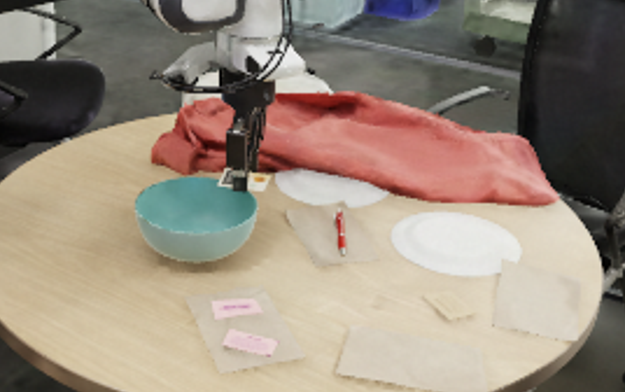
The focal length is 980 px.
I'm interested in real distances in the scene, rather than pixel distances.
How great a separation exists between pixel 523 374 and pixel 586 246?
1.191 ft

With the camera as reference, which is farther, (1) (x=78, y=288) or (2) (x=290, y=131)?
(2) (x=290, y=131)

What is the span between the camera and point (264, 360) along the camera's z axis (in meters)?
1.157

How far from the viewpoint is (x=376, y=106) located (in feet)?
5.560

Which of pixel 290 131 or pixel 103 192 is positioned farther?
pixel 290 131

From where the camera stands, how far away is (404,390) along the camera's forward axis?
3.699ft

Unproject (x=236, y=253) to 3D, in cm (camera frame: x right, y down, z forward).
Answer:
(-10.6, 8.0, 138.0)

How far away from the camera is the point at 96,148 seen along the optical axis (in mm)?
1668

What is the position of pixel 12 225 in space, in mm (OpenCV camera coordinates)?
(-431, 41, 1410)

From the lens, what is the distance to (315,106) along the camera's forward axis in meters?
1.757

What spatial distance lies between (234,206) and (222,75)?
0.696 feet

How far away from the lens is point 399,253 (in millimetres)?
1408

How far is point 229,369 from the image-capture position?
3.731ft

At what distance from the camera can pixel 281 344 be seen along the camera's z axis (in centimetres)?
118.5

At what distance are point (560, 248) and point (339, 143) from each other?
0.392 meters

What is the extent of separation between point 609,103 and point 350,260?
109.3cm

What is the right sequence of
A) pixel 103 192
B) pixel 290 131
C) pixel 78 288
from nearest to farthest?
1. pixel 78 288
2. pixel 103 192
3. pixel 290 131
